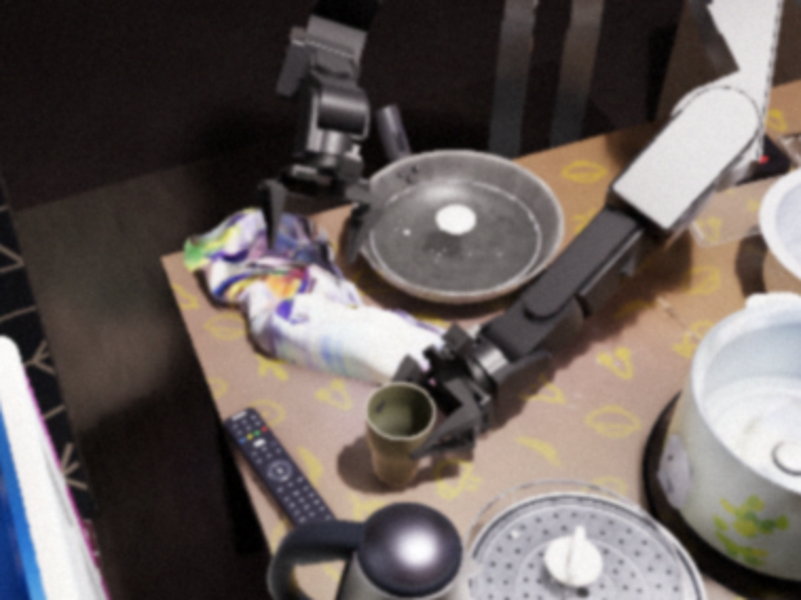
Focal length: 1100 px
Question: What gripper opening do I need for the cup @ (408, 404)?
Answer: The cup @ (408, 404): about 0.07 metres.

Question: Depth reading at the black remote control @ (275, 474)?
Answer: 1.27 metres, roughly.

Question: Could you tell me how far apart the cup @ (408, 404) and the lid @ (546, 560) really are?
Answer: The distance is about 0.23 metres.

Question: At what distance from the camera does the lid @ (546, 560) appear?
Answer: Its depth is about 1.11 metres.

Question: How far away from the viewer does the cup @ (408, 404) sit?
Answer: Roughly 1.24 metres.

